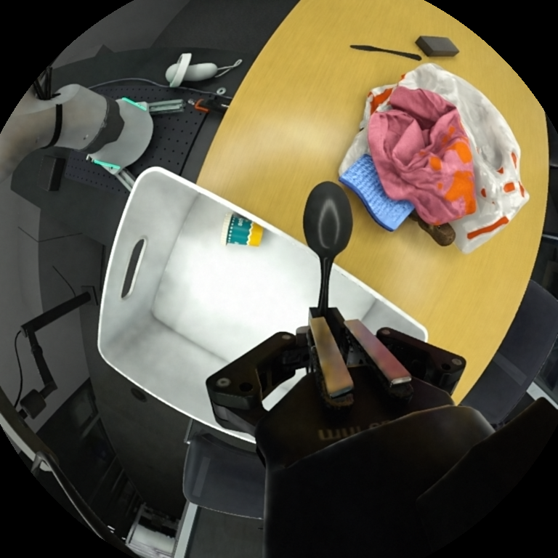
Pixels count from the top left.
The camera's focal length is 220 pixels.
Query: Where does the pink cloth @ (412, 147) sit laterally compared with the fingertips, in cm?
Result: right by 14.5 cm
Query: What side-to-side motion aligns the claw with the teal yellow clay tub @ (248, 232), in cm?
Result: left by 7.9 cm
Query: What distance along the pointing axis separates the jaws from the pink cloth @ (412, 147), in cm?
Result: 10.1 cm
Query: How far forward along the approach axis does the teal yellow clay tub @ (248, 232) sit relative to the gripper's fingertips, in cm?
Result: 15.3 cm
